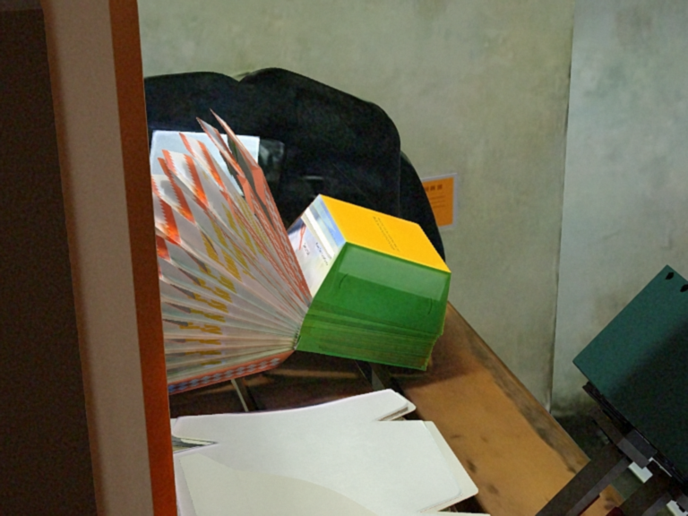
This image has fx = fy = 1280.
Q1. How far away from the viewer does the flattened white carton at [412, 475] sit in cm?
A1. 81.8 centimeters.

Q2. Of pixel [293, 451] and pixel [322, 176], which has the smaller depth?
A2. Pixel [293, 451].

Q3. What's the depth to pixel [673, 351] in cm?
A3. 66.1 centimeters.

Q4. How far is pixel [355, 162] from me, looking through this camera in cm?
A4. 120.8 centimeters.

Q5. 200 centimeters: is pixel [205, 88] farther than that from the camera? Return a boolean.
A5. False

Q6. In terms of distance from the camera, does pixel [279, 145] exceed pixel [186, 378]? Return a boolean.
A6. True

